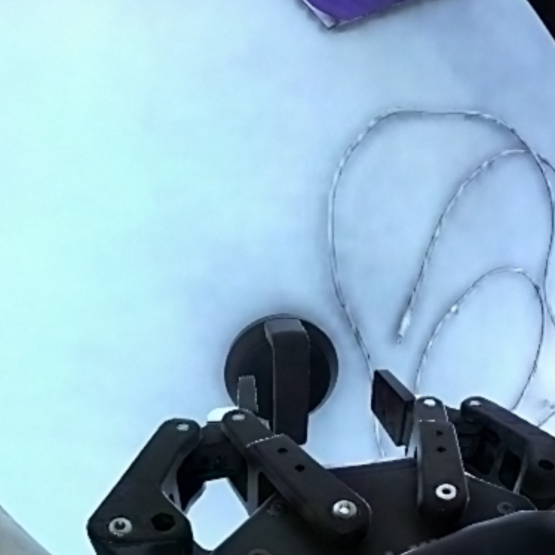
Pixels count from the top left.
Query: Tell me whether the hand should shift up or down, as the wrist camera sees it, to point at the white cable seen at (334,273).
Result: up
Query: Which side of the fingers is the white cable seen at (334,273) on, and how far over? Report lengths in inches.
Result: 0.8 in right
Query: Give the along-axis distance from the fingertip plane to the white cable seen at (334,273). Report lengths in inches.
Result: 1.9 in
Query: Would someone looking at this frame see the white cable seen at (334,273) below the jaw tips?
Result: no
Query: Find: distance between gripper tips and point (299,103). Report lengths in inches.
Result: 7.1 in
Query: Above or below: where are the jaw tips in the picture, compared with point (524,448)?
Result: above
